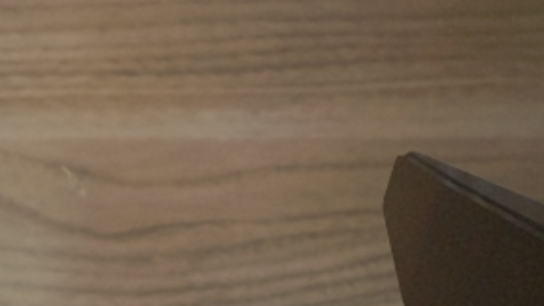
Operator: How much does the wrist need to advance for the fingertips to be even with the spot at 191,299?
Robot: 4.1 inches
Operator: Which side of the fingers is the spot at 191,299 on, and how far over?
Robot: 0.9 inches right
Operator: How far past the fingertips, in the pointing direction, is the spot at 79,150?
Robot: 5.7 inches
Operator: Whether the spot at 79,150 is to the gripper's right.
Robot: no
